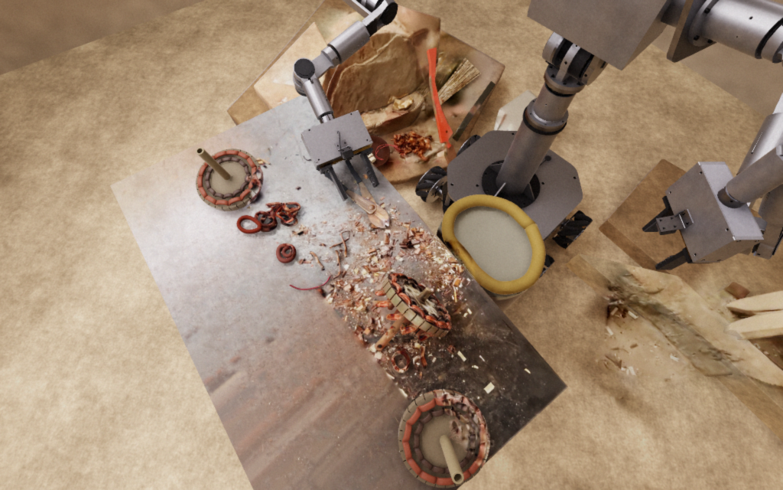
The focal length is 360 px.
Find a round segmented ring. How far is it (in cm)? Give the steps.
Position in the image: (447, 419)
Edges: (398, 438), (490, 438)
Size in the image = 490 - 398 = 92 px
Actual size ≈ 15.4 cm
Depth = focal length * actual size / size in the image = 360 * 15.4 / 92 = 60.3 cm
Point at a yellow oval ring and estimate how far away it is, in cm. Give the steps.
Position in the image: (485, 200)
Edges: (459, 199), (534, 284)
Size in the image = sqrt((534 - 459)^2 + (284 - 199)^2) = 113 px
Actual size ≈ 35.9 cm
Depth = focal length * actual size / size in the image = 360 * 35.9 / 113 = 114.4 cm
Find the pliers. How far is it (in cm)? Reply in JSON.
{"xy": [370, 207], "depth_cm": 84.8}
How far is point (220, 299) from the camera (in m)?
0.765
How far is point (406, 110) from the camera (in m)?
1.859
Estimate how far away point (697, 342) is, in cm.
151.0
